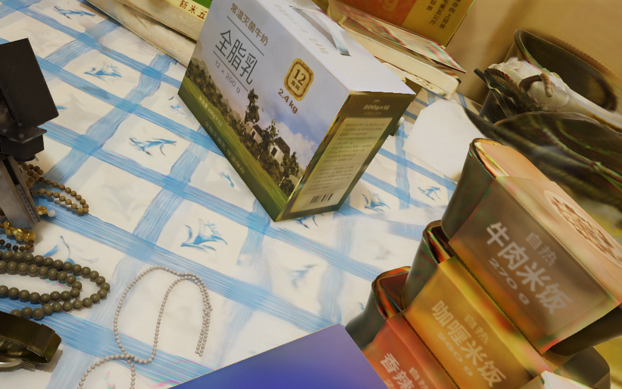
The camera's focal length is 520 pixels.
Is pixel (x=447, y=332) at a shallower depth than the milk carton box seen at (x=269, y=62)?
Yes
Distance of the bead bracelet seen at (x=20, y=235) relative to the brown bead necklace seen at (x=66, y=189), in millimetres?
80 mm
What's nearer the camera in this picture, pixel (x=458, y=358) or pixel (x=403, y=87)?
Pixel (x=458, y=358)
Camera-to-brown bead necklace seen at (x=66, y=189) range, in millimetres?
546 mm
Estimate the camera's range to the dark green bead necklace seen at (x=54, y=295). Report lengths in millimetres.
449 mm
